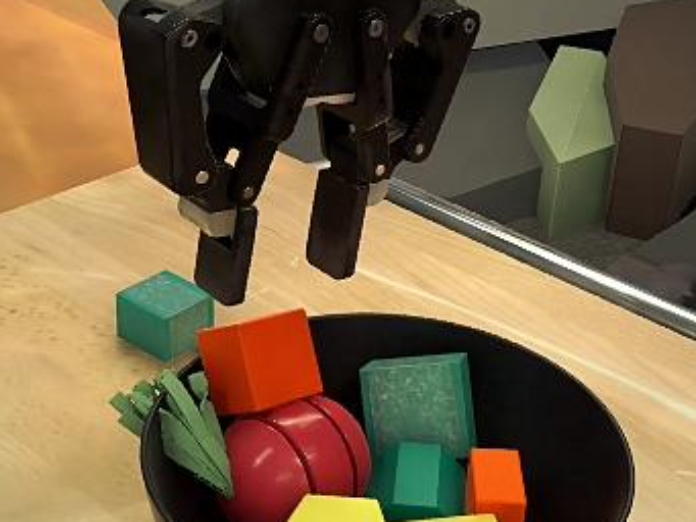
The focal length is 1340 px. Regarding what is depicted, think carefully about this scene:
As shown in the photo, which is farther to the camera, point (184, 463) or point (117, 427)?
point (117, 427)

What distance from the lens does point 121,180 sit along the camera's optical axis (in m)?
0.78

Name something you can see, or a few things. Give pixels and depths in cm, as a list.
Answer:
- red block [276,372]: 48.9 cm
- green block [392,390]: 51.3 cm

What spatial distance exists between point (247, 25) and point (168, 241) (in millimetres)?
319

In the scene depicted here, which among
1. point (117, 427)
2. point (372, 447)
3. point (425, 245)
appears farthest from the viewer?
point (425, 245)

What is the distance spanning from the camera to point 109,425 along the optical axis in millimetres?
575

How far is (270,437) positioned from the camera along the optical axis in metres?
0.48

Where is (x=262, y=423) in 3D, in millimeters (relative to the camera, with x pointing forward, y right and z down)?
(484, -31, 59)

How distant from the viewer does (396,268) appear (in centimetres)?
70.8

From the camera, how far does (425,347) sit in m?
0.54

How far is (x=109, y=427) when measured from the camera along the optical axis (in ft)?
1.88

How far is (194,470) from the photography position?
0.48 meters

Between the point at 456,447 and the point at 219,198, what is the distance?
0.14m

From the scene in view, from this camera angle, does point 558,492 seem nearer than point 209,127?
No

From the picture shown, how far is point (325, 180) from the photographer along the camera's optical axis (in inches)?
19.30

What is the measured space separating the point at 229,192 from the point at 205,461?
105mm

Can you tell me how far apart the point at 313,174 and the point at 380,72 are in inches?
13.84

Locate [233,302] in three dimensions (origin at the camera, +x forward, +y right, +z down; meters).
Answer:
(0.461, -0.039, 0.014)
